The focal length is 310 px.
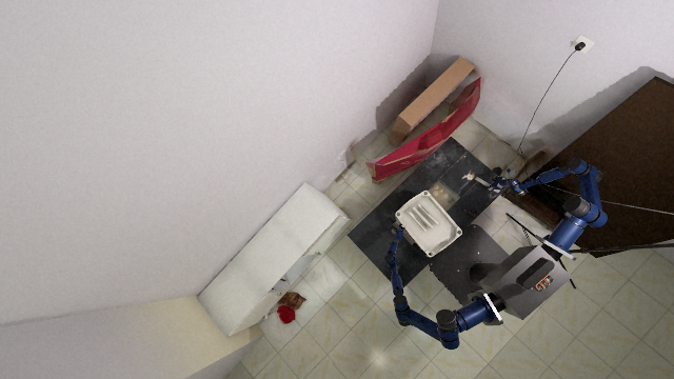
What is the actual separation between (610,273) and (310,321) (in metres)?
2.421

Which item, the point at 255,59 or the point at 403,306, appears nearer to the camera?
the point at 255,59

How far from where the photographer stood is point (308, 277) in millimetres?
2814

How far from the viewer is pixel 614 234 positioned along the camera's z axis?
214.3 centimetres

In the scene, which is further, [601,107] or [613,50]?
[601,107]

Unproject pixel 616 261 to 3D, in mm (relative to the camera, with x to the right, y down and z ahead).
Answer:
(2168, 559, 2414)

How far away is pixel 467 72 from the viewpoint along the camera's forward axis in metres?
2.223

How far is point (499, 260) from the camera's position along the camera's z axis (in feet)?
7.266

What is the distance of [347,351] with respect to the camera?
2.617 m

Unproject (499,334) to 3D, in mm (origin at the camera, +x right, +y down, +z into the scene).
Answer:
(1278, 1137, 2445)

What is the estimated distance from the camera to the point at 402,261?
90.32 inches

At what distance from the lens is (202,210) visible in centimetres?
169.5

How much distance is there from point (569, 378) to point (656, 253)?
116.7cm

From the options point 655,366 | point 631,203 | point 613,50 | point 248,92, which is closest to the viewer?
point 248,92

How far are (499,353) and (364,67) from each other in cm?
235.1

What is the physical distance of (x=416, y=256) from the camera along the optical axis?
2285mm

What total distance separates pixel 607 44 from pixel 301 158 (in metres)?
1.733
